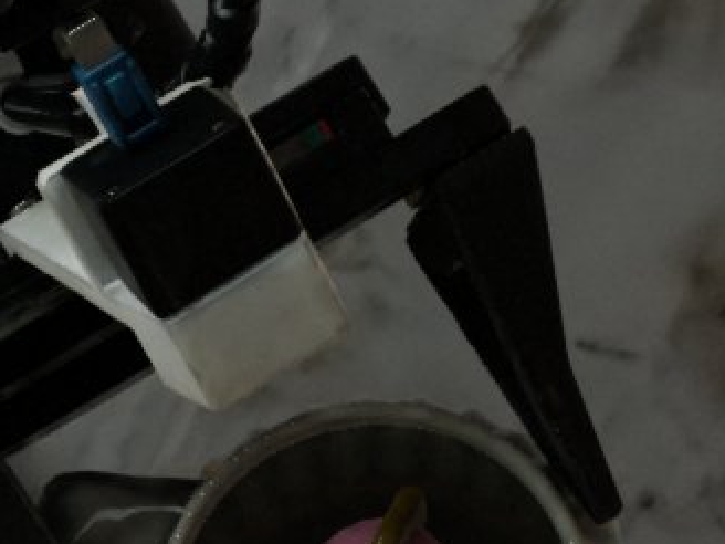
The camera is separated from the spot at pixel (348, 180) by 0.976 metres.
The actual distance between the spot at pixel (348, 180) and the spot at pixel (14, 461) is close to 0.395 metres.
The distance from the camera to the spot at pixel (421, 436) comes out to 1.058 metres.
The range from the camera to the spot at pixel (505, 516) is 1.066 metres.
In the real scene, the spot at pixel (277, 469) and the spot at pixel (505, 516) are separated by 0.048 metres, point to point.
